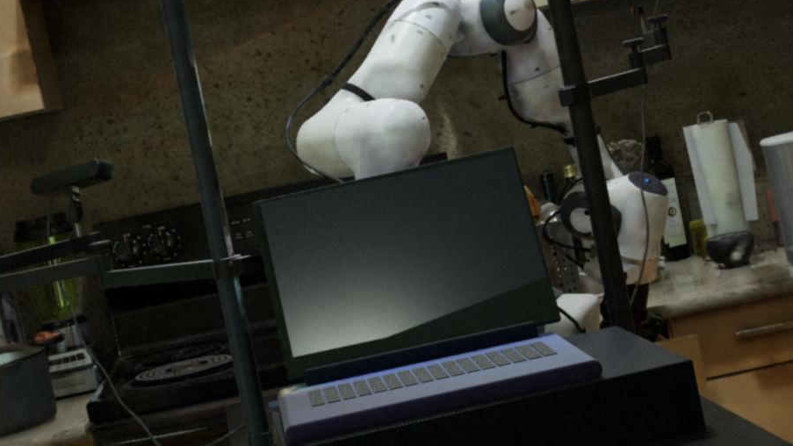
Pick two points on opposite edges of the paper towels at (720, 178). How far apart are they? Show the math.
Real span ≈ 12.4 cm
Edges: (695, 184), (753, 171)
Span in the image = sqrt((753 - 695)^2 + (184 - 171)^2) = 59 px
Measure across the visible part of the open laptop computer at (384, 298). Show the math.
Real span ≈ 35.9 cm
Edges: (276, 322), (546, 263)
Span in the image = sqrt((546 - 276)^2 + (322 - 263)^2) = 276 px
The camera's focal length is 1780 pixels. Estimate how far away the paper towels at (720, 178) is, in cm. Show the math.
Distance = focal length * real span / span in the image = 1780 * 12.4 / 59 = 374.1 cm
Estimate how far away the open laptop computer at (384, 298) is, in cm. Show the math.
Distance = focal length * real span / span in the image = 1780 * 35.9 / 276 = 231.5 cm
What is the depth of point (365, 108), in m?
2.68
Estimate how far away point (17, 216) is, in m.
3.79
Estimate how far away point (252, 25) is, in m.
3.79
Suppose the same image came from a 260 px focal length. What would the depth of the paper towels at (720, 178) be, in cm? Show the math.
Distance = focal length * real span / span in the image = 260 * 12.4 / 59 = 54.6 cm
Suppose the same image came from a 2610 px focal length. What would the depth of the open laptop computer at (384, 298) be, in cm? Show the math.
Distance = focal length * real span / span in the image = 2610 * 35.9 / 276 = 339.5 cm
